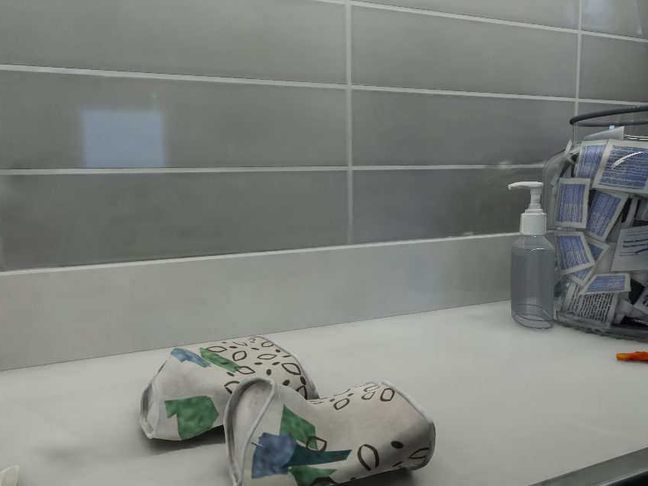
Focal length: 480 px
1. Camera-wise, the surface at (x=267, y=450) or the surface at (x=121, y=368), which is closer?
surface at (x=267, y=450)
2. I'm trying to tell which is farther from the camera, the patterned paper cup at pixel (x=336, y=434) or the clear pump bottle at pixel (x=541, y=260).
clear pump bottle
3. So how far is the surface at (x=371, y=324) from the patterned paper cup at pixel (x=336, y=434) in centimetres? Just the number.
33.5
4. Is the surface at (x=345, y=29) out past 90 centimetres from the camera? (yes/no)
No.
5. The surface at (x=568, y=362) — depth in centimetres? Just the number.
47.8
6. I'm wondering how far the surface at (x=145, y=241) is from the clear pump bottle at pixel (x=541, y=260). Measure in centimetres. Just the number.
45.5
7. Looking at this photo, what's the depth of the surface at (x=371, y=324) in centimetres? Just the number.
61.5
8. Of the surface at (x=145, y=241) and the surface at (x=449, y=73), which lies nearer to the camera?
surface at (x=145, y=241)
